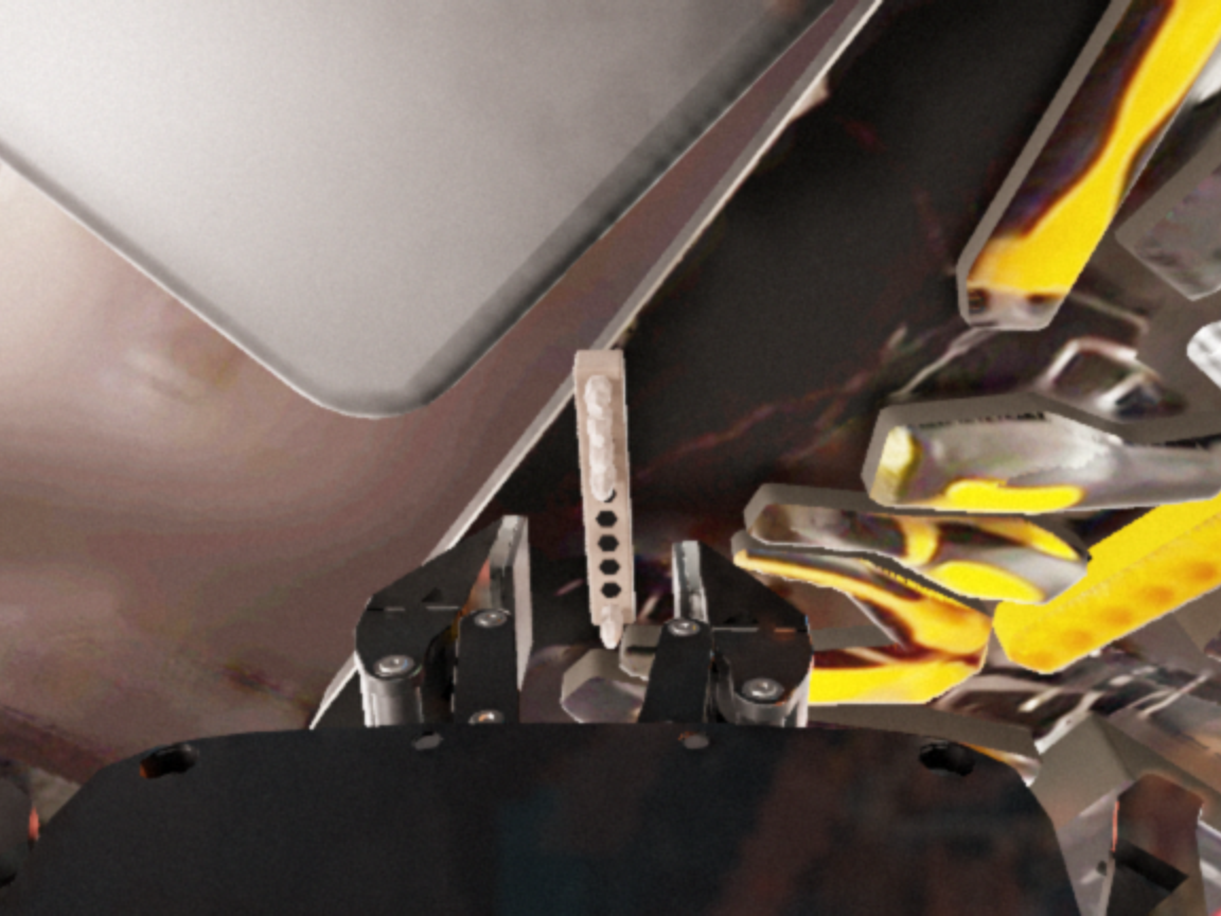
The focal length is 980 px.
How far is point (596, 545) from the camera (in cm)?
26.5
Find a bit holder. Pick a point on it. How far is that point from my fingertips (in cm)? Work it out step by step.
Where the fingertips would meet: at (600, 594), depth ≈ 18.8 cm
Bit holder: at (596, 484), depth ≈ 24.3 cm
Forward = object depth - fingertip depth = 24.3 - 18.8 = 5.5 cm
Right of the fingertips ≈ -0.3 cm
Down from the fingertips ≈ -2.0 cm
Distance = √(forward² + right² + down²) = √(5.5² + (-0.3)² + (-2.0)²) = 5.9 cm
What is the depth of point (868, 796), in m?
0.07
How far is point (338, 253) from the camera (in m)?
0.56
